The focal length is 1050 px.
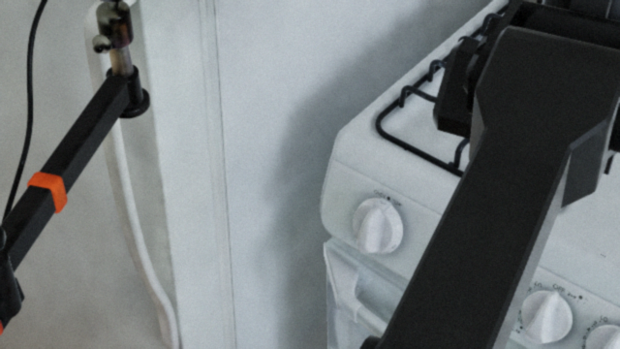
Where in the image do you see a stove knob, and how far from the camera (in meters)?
(536, 310), 1.022 meters

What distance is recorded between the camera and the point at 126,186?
3.412 ft

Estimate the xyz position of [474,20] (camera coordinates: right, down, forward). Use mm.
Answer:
(201, -188, 1287)

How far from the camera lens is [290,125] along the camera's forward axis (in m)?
1.237

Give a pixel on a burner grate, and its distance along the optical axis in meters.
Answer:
(404, 92), 1.159 meters

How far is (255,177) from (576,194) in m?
0.774

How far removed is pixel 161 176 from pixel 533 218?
0.695 meters

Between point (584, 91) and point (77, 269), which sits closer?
point (584, 91)

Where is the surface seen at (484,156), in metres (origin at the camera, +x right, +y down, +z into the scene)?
(0.075, -0.008, 0.449)

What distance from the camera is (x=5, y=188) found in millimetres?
1354

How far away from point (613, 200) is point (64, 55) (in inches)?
22.52

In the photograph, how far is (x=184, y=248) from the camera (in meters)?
1.171

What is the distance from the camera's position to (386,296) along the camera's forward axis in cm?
118.2

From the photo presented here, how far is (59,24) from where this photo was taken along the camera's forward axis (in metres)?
1.035

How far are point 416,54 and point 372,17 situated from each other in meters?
0.165

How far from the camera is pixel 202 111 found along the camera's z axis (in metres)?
1.078

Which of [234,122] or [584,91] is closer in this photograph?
[584,91]

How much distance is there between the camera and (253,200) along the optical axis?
124.7 cm

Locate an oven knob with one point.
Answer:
(374, 222)

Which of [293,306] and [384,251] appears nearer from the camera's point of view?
[384,251]
